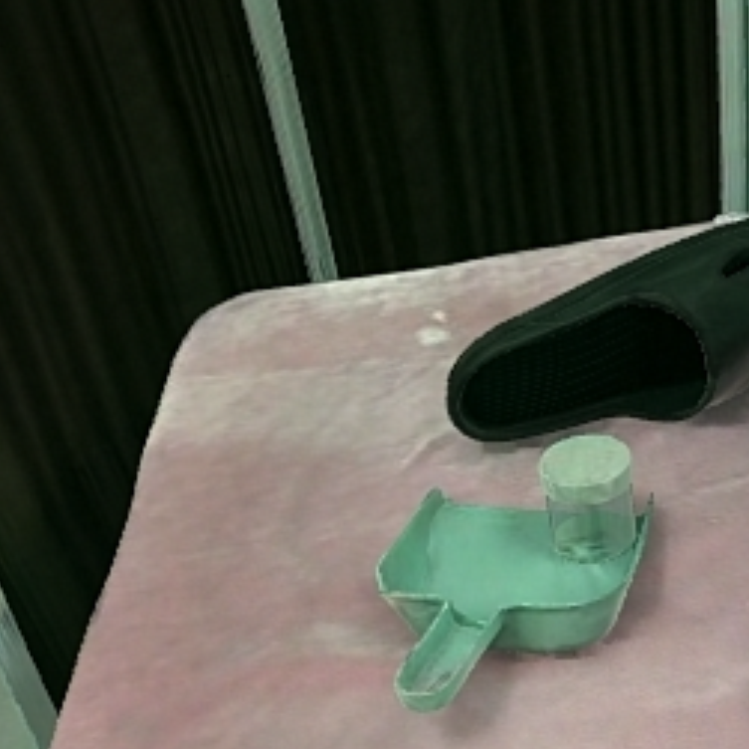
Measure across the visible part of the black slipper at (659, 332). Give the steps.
Real size ≈ 10.0 cm
Opposite edges: (627, 263), (697, 414)
Size in the image = √((697 − 627)² + (414 − 263)²) = 166 px
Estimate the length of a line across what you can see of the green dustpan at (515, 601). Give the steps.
Real size ≈ 11.7 cm
Opposite edges: (385, 598), (620, 605)
Size in the image = √((620 − 385)² + (605 − 598)²) = 235 px
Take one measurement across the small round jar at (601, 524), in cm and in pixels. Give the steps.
Real size ≈ 4.4 cm
Opposite edges: (552, 532), (634, 520)
Size in the image = √((634 − 552)² + (532 − 520)²) = 83 px
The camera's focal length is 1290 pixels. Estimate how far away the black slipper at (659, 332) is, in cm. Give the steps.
Distance = focal length × real size ÷ size in the image = 1290 × 10.0 ÷ 166 = 77.7 cm
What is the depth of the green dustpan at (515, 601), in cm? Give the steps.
Distance = focal length × real size ÷ size in the image = 1290 × 11.7 ÷ 235 = 64.2 cm
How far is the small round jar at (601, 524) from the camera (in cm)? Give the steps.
Distance = focal length × real size ÷ size in the image = 1290 × 4.4 ÷ 83 = 68.4 cm
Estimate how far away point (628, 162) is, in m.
1.290
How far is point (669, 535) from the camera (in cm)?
70.2
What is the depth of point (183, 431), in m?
0.885
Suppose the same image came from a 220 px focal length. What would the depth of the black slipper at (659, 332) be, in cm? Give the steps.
Distance = focal length × real size ÷ size in the image = 220 × 10.0 ÷ 166 = 13.3 cm
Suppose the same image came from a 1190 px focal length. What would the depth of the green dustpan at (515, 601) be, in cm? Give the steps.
Distance = focal length × real size ÷ size in the image = 1190 × 11.7 ÷ 235 = 59.2 cm
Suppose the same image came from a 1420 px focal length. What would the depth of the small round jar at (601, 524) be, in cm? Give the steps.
Distance = focal length × real size ÷ size in the image = 1420 × 4.4 ÷ 83 = 75.3 cm
